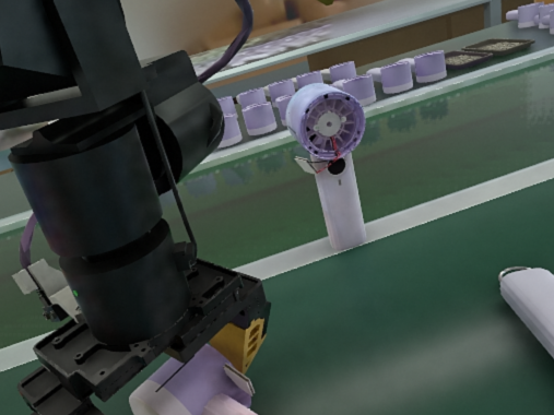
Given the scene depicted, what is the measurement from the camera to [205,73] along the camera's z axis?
29.8 centimetres

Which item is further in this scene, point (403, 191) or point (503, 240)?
point (403, 191)

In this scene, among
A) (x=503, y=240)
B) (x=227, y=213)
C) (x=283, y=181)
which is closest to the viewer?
(x=503, y=240)

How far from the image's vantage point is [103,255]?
0.215m

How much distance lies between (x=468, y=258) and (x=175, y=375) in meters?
0.286

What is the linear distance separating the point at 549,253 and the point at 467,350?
0.459 ft

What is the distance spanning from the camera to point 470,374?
1.013 feet

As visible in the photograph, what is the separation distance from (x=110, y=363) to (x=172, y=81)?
0.511 ft

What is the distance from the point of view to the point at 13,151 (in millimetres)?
197

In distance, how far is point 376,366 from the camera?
1.096ft

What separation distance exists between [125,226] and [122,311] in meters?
0.045

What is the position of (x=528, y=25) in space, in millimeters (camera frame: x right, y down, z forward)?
(687, -498, 1209)

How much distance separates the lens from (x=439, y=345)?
33.7 cm

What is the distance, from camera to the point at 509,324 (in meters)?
0.338

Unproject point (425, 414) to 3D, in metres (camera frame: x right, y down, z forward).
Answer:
(0.097, 0.135, 0.291)

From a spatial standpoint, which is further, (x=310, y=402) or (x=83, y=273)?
(x=310, y=402)

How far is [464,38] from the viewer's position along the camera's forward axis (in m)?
1.302
